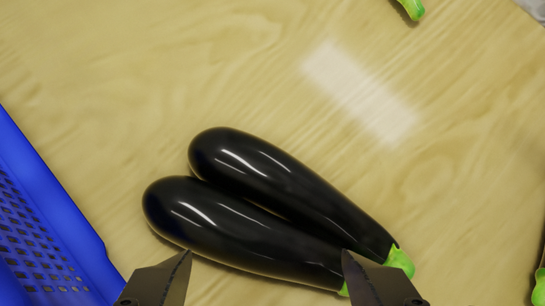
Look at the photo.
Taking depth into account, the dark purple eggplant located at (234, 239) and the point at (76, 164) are 119 mm apart.
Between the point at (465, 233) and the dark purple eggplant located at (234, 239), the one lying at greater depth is the point at (465, 233).
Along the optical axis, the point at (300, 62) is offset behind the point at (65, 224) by 91 mm.
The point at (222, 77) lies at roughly 369 mm from the camera.
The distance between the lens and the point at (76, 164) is 319 mm.
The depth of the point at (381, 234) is 317 mm.
